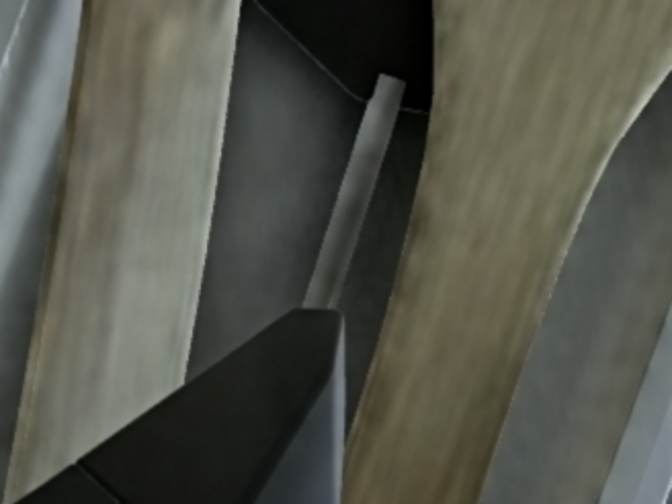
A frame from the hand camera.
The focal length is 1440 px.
camera to the spot at x=314, y=449 distance pls about 9.0 cm
Find the depth of the spot at x=429, y=353. about 17.6 cm
Is distance camera to the spot at x=597, y=76 smaller than 30 cm? Answer yes or no. yes
Looking at this photo, what's the depth of the spot at x=650, y=443? about 17.1 cm
How far does the spot at x=224, y=21 lie from the point of view of this shot? about 16.6 cm
How much distance lies between the spot at x=152, y=281 and the spot at x=314, y=449, point to point? about 8.1 cm
Between the spot at x=429, y=353 and the spot at x=650, y=443, what's the distance? about 2.9 cm
